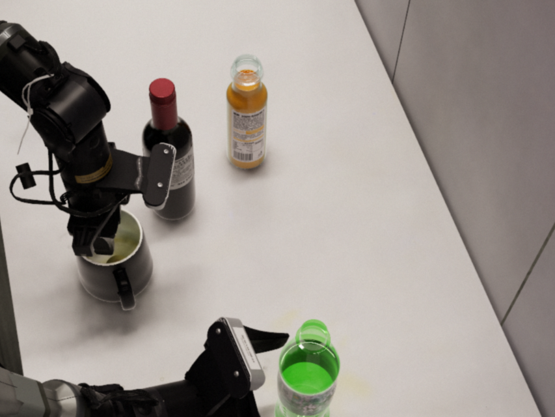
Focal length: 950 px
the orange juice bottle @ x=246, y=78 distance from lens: 1.146 meters
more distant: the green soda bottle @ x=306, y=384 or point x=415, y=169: Point x=415, y=169
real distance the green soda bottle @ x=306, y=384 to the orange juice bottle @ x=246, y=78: 0.397 meters
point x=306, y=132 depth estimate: 1.330 meters
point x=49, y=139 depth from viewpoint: 0.934 meters
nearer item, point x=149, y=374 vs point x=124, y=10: Point x=149, y=374
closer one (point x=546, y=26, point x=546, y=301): Point x=546, y=26
